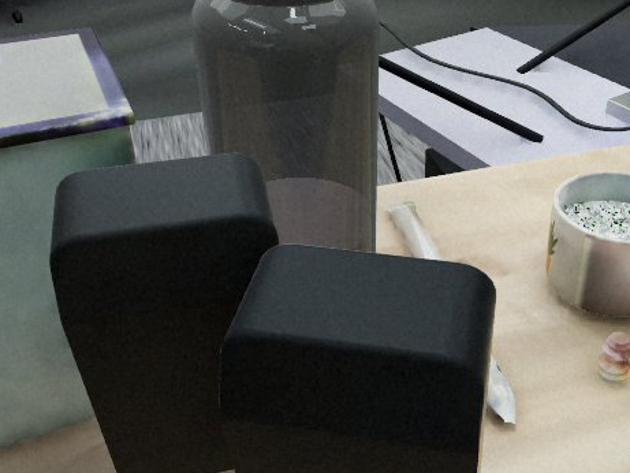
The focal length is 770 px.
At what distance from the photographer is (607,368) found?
1.273 feet

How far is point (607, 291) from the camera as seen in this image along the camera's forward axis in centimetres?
41.9

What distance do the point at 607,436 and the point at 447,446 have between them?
20.9 cm

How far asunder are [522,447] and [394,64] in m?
0.716

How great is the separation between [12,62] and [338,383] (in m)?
0.256

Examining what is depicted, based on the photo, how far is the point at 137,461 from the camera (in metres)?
0.294

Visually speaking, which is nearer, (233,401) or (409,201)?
(233,401)

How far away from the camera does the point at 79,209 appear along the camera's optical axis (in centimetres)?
24.1

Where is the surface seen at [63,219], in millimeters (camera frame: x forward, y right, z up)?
(240, -75, 5)

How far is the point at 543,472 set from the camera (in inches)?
13.67

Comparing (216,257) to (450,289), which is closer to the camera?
(450,289)

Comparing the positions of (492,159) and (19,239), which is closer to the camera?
(19,239)

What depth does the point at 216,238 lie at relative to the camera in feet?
0.783

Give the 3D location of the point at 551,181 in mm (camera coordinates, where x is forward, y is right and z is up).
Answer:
(566, 178, 42)

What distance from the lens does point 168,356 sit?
0.259 metres

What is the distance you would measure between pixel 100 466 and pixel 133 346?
144 mm

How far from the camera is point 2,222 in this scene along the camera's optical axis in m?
0.327
